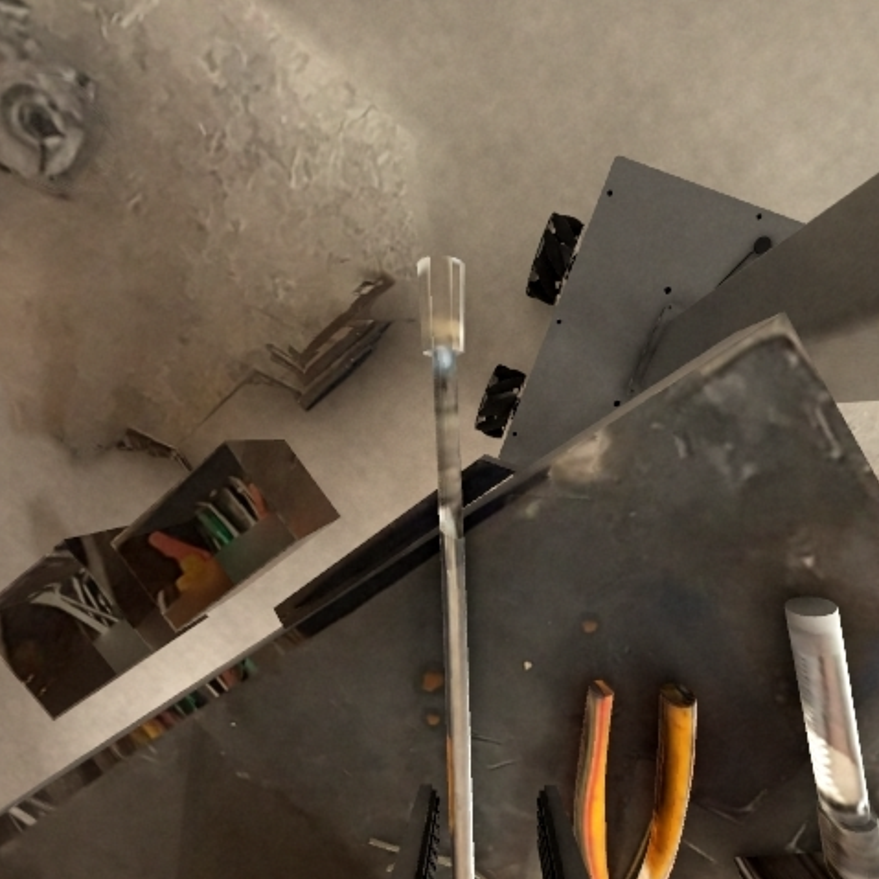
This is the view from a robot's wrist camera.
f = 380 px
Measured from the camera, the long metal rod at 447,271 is 0.168m away.
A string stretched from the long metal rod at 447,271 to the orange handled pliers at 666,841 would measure 0.307m.
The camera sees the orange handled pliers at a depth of 0.203m.
